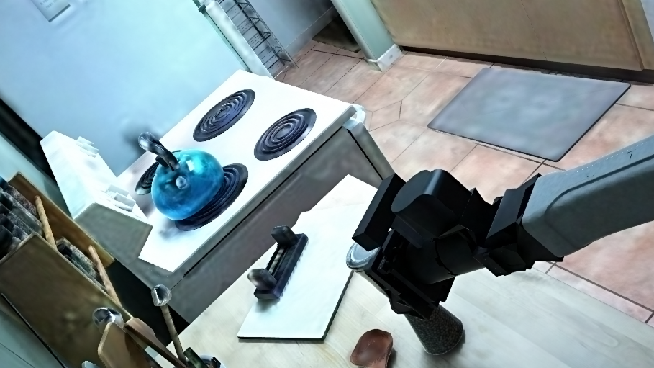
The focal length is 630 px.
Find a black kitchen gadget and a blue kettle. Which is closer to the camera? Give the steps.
Black kitchen gadget: pixel (280, 264), depth ≈ 115.6 cm
Blue kettle: pixel (180, 198), depth ≈ 148.5 cm
Compare the depths: 115.6 < 148.5
Closer: black kitchen gadget
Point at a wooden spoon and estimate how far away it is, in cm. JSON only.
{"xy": [368, 355], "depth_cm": 91.1}
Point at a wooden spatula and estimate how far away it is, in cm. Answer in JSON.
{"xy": [134, 366], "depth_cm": 78.1}
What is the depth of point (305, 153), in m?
1.48
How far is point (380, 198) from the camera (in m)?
0.70
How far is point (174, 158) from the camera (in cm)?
143.9
